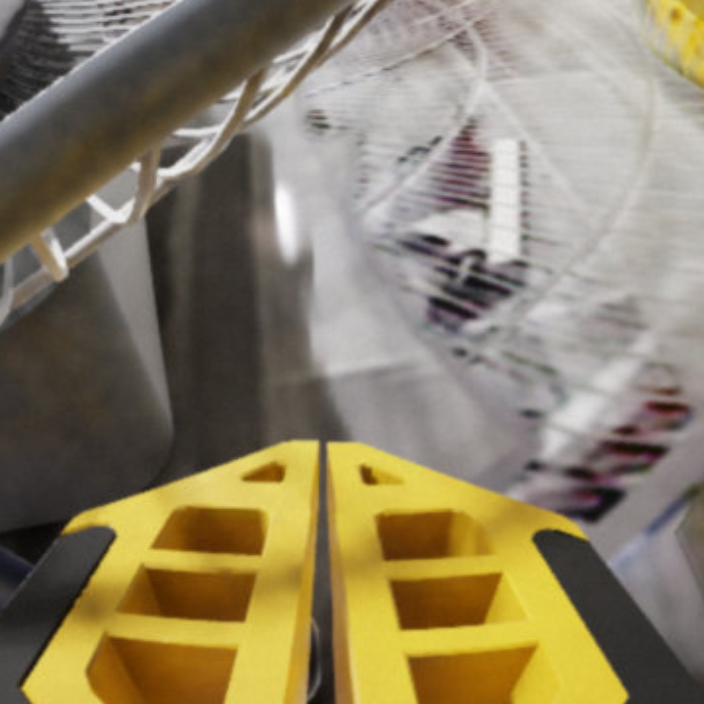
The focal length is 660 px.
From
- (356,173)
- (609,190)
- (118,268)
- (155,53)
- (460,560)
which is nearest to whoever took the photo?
(155,53)

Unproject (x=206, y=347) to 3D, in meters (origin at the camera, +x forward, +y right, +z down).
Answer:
(0.168, -0.038, -0.001)

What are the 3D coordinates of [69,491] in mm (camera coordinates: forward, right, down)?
(127, -58, 31)

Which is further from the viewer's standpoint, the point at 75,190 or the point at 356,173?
the point at 356,173

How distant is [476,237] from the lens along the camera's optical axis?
18.9 centimetres

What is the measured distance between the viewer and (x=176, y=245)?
0.655 feet

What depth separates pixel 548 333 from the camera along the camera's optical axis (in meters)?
0.160

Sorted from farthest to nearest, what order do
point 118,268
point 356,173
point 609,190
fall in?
point 356,173 > point 609,190 > point 118,268

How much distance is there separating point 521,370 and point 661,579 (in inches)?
2.36

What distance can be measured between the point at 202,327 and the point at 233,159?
89 mm

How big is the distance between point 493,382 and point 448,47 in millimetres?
208

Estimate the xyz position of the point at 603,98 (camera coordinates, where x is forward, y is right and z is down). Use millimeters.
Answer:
(243, 105, -100)

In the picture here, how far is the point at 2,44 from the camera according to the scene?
0.122 m

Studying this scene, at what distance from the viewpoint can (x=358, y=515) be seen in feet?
0.232

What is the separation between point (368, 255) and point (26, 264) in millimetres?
103

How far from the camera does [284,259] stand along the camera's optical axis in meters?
0.190

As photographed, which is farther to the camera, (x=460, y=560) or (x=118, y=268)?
(x=118, y=268)

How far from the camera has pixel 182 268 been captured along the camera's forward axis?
191mm

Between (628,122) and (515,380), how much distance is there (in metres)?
0.139

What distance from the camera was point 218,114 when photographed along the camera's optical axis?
26.3 cm

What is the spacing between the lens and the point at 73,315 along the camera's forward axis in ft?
0.343

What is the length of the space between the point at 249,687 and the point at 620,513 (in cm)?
10.1

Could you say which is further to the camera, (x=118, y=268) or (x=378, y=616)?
(x=118, y=268)
